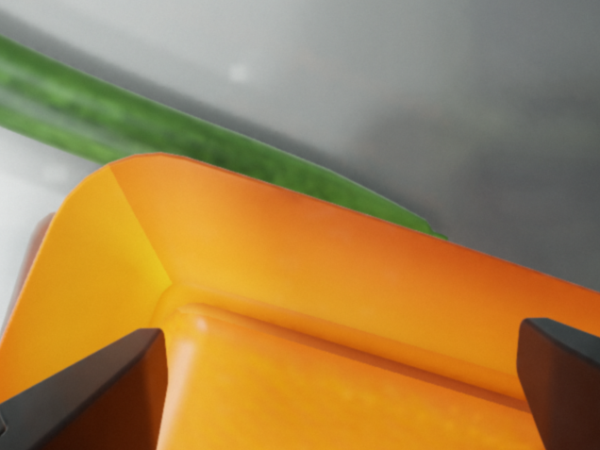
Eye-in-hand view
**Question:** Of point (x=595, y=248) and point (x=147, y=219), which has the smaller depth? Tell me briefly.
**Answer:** Point (x=147, y=219).

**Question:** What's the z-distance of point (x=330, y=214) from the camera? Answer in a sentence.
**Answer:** Its depth is about 14.8 centimeters.

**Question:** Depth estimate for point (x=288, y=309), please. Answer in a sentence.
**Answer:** It's roughly 16.8 centimeters from the lens.

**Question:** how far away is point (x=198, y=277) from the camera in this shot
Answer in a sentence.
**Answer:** That's 16.1 centimeters.

